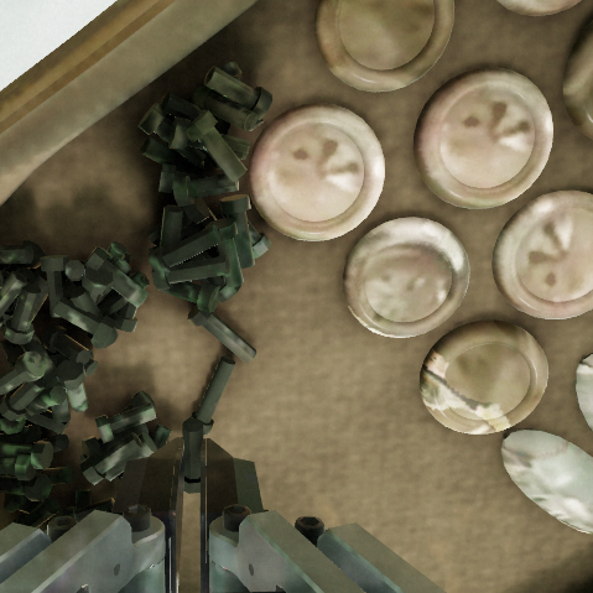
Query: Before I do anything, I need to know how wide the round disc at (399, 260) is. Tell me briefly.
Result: Somewhere near 42 mm.
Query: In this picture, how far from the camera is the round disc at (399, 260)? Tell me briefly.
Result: Maybe 218 mm.
